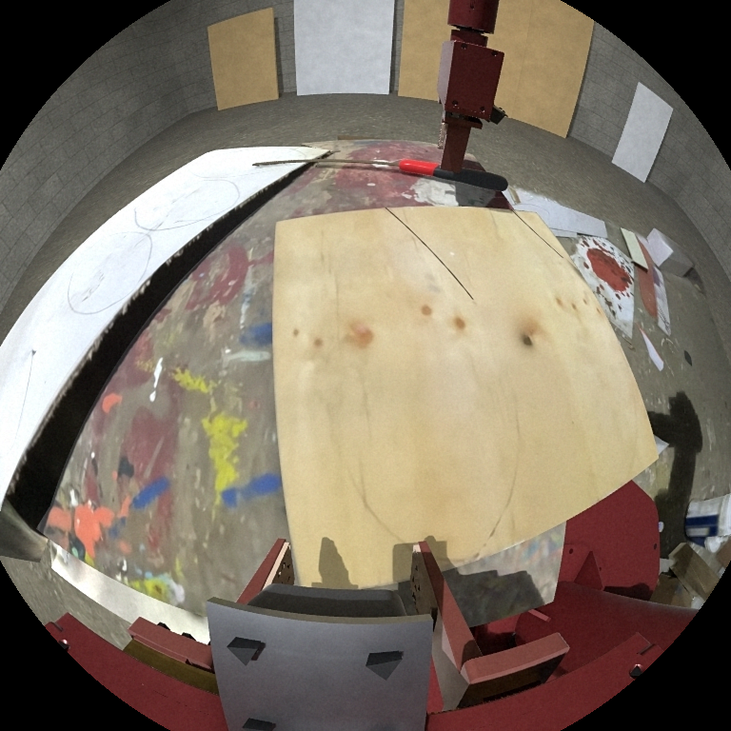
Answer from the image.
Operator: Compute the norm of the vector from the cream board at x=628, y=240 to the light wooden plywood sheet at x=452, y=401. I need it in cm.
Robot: Best guess: 178.0 cm.
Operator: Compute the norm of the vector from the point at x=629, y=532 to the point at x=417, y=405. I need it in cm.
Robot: Best guess: 52.7 cm.
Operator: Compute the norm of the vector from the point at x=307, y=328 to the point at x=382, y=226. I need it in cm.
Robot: Best guess: 13.2 cm.
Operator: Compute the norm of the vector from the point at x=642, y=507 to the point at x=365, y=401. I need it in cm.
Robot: Best guess: 58.6 cm.
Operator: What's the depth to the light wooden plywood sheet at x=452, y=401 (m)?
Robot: 0.179 m, roughly.
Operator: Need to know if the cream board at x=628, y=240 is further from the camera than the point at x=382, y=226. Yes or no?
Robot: yes
